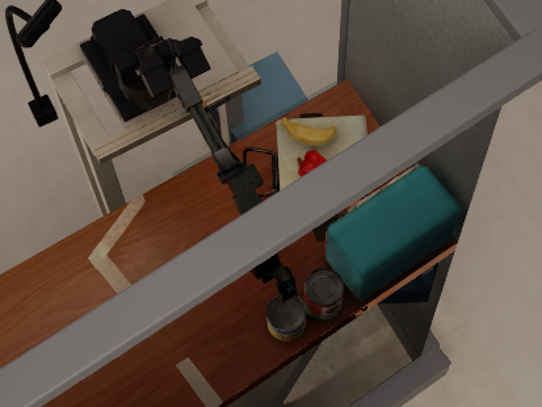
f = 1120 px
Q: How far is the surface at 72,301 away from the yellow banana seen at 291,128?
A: Approx. 1.6 feet.
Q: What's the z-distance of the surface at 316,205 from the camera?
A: Approx. 4.2 feet.
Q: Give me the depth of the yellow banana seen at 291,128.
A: Approx. 6.3 feet.
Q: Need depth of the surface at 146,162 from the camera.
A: Approx. 9.5 feet.
